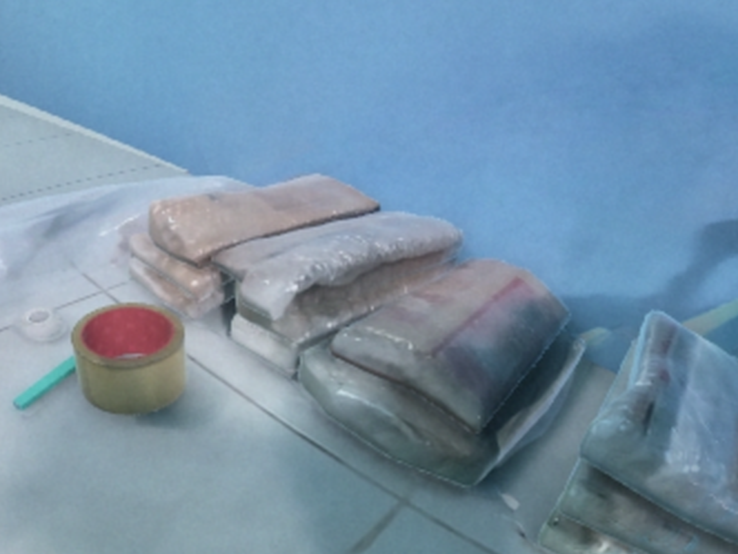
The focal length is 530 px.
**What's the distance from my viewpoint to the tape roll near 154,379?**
Around 39.0 cm.

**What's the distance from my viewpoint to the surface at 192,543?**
Around 29.6 cm.

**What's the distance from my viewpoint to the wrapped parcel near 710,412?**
Around 32.9 cm.

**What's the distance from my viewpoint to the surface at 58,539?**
Around 27.1 cm.

